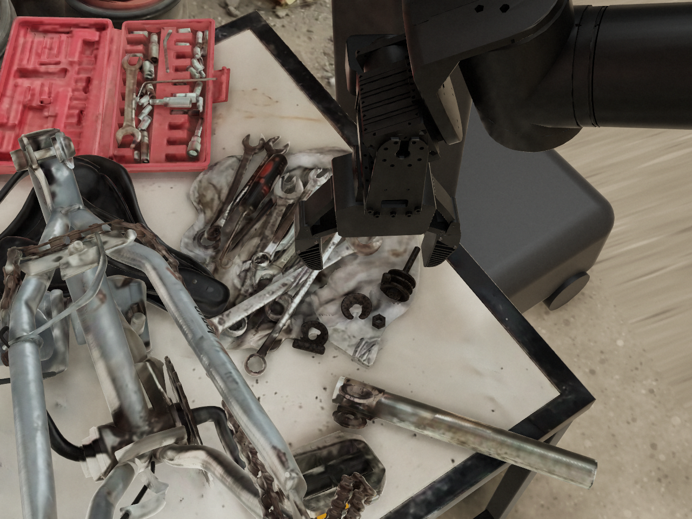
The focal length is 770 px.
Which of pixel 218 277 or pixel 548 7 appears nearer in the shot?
pixel 548 7

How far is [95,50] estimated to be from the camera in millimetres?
979

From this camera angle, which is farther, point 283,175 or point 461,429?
point 283,175

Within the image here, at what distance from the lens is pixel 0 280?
2.519ft

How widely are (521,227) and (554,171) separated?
5.48 inches

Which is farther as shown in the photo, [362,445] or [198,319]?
[362,445]

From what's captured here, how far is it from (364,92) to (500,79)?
0.330 feet

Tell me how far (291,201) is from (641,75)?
48.1 cm

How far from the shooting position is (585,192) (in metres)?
1.363

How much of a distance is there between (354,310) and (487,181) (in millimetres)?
662

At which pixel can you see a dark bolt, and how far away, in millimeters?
(399, 291), 787 millimeters

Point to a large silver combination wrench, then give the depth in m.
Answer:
[294,280], 0.804 m

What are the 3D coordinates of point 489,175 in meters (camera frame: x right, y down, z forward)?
(0.258, -0.150, 1.385)

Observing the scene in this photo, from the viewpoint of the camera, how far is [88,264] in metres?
0.515

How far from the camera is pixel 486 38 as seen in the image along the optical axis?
443 mm

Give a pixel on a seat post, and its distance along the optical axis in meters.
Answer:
(355, 404), 0.726 meters

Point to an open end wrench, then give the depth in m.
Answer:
[278, 211], 0.859 m

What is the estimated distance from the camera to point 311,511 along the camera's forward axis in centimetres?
63.7

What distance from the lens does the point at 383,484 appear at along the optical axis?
2.198 feet

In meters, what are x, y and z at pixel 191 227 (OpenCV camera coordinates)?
(-0.170, -0.035, 0.850)

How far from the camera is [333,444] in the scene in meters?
0.701
